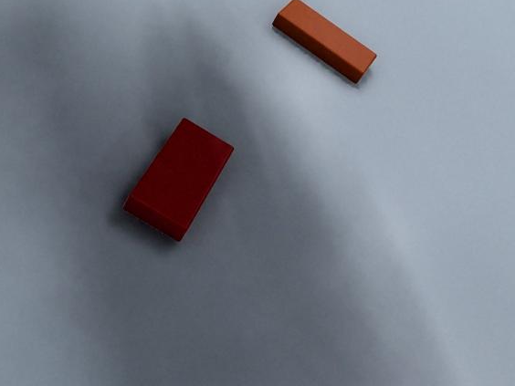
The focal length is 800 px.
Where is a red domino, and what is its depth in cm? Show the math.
Pixel: (170, 182)
Endpoints: (152, 162), (207, 195)
Apparent span = √((207 - 152)² + (195 - 162)²) = 64 px
Actual span ≈ 1.9 cm
Distance = focal length · actual span / apparent span = 800 · 1.9 / 64 = 23.8 cm
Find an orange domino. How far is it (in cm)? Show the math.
Pixel: (329, 39)
Endpoints: (282, 9), (367, 69)
Apparent span = √((367 - 282)² + (69 - 9)²) = 104 px
Actual span ≈ 4.3 cm
Distance = focal length · actual span / apparent span = 800 · 4.3 / 104 = 33.1 cm
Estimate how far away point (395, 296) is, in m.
0.260
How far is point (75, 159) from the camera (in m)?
0.239
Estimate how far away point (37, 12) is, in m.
0.275
